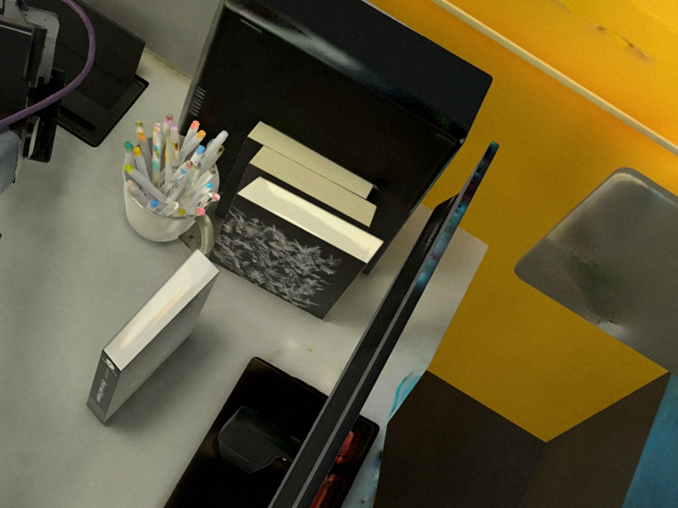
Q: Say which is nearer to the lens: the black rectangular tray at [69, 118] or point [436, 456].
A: the black rectangular tray at [69, 118]
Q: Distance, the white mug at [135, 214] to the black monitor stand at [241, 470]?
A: around 0.3 m
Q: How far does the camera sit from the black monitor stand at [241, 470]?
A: around 1.3 m
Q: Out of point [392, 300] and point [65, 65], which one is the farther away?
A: point [65, 65]
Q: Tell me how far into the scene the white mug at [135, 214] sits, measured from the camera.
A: around 1.3 m
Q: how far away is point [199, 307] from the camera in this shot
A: around 1.2 m
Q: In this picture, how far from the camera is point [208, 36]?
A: around 1.2 m
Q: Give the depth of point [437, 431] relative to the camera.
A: around 2.2 m
